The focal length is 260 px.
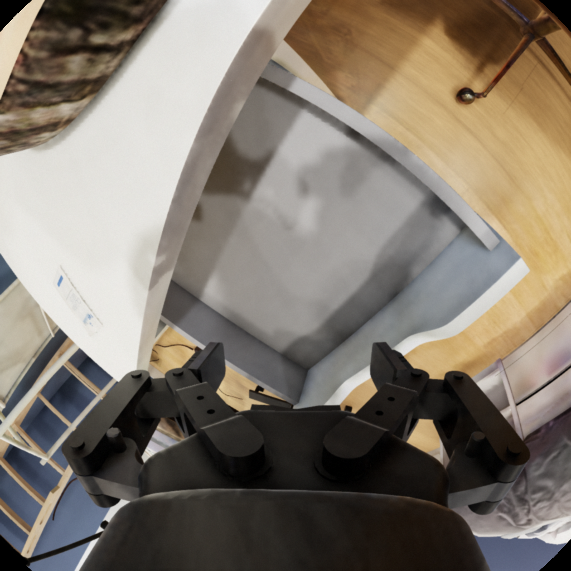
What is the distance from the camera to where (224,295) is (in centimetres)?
34.8

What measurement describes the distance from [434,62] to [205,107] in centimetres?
84.0

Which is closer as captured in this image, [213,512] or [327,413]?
[213,512]

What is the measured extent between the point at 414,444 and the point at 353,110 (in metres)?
2.07

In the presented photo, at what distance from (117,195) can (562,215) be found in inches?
47.35

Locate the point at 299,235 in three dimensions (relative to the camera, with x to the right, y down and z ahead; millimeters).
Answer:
(14, -52, 269)

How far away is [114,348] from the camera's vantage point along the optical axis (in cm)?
24.7

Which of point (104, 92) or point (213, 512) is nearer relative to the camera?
point (213, 512)

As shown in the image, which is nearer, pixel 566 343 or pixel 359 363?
pixel 359 363

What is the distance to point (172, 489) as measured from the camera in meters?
0.04

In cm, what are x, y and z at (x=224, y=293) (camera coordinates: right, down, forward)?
(-8.2, 1.1, 34.7)

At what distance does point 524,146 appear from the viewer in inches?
19.93

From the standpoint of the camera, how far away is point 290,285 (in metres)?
0.31

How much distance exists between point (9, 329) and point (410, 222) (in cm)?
111.9

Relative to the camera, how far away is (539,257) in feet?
2.17

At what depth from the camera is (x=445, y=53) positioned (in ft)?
1.48

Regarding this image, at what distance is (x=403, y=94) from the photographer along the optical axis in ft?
1.89
